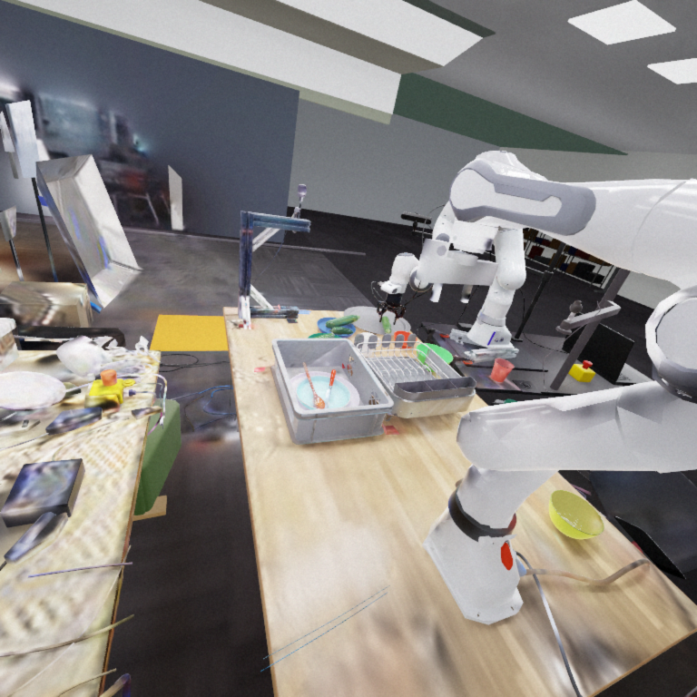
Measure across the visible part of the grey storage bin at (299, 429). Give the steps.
Actual size ≈ 33.1 cm
Edges: (277, 393), (379, 380)
Size in pixels = sqrt((379 - 277)^2 + (393 - 380)^2) = 103 px
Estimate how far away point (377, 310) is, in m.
1.663
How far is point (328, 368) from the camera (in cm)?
129.1
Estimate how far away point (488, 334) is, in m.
1.562
